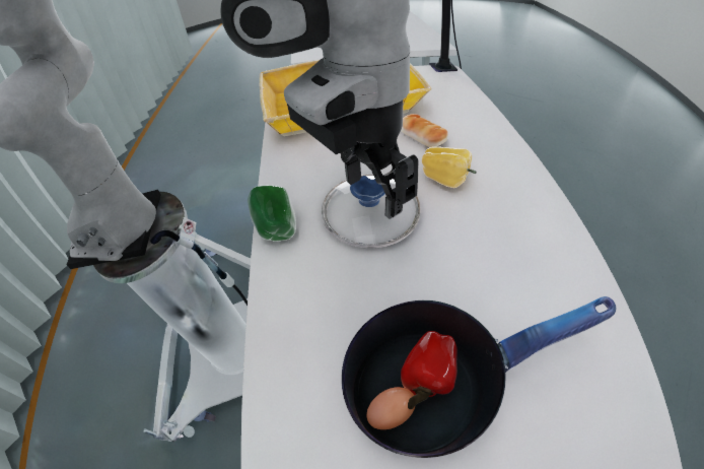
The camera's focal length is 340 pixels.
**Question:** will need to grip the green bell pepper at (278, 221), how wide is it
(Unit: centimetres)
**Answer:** 7.0 cm

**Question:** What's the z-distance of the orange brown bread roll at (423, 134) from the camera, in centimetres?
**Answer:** 67.2 cm

